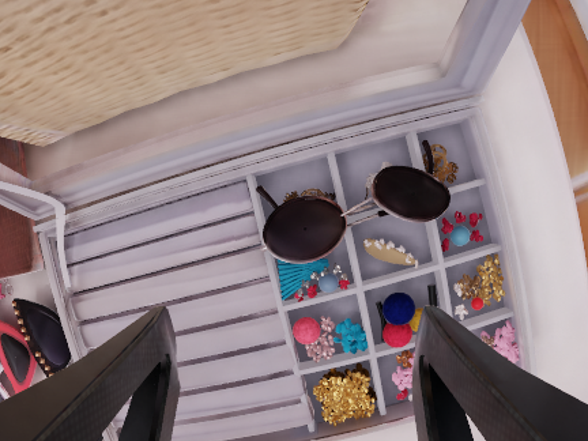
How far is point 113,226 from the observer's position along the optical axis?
26.3 cm

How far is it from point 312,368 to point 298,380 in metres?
0.013

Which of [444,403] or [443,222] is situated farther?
[443,222]

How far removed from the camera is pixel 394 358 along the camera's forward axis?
27.1 centimetres

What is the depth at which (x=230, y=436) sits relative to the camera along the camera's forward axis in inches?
10.29

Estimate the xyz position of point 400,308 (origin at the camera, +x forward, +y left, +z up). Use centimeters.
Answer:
(25.0, -6.8, -5.6)

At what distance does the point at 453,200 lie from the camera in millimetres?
267

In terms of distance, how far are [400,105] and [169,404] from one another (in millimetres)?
214

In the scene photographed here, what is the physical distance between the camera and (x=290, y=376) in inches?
10.23

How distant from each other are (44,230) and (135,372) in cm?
24.6

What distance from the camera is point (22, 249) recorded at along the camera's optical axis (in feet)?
0.868

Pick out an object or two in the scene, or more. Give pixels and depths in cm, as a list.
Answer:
- multicolor pom pom accessory [391, 312]: 25.2 cm
- jewelry display case [213, 37]: 15.7 cm
- black round sunglasses [325, 221]: 24.0 cm

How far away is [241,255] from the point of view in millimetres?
260

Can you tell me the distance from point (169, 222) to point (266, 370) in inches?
4.62

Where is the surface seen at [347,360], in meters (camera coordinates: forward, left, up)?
(0.259, -0.036, -0.092)

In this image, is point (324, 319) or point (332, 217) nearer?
point (332, 217)

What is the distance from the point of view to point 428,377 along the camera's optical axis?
0.090 metres

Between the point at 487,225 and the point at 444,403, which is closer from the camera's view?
the point at 444,403
